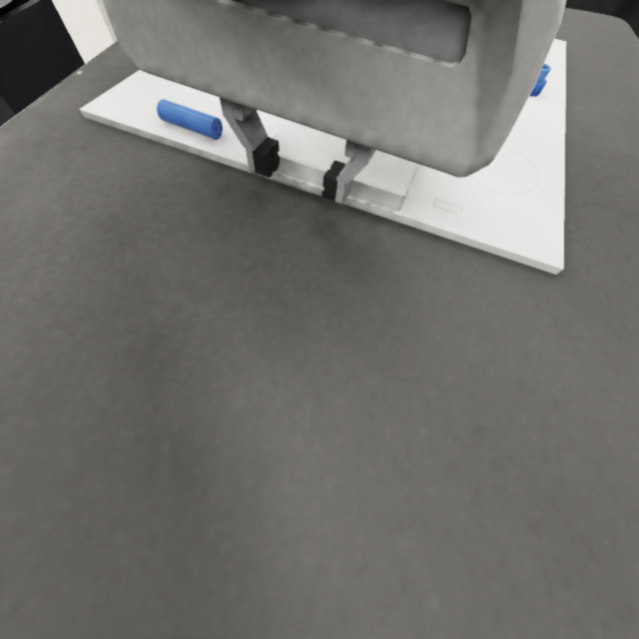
What's the distance to the surface at (56, 552) from the camera position, in centimetres? Roughly is fine. Write numbers in words. Answer: twelve centimetres
Distance, the surface at (130, 417) to the surface at (242, 557), in centimetres? Roughly is fine. Write numbers in words. Answer: eight centimetres
Judging by depth only, is the surface at (130, 417) nearer to the viewer than the surface at (242, 557)? True or false? Answer: false
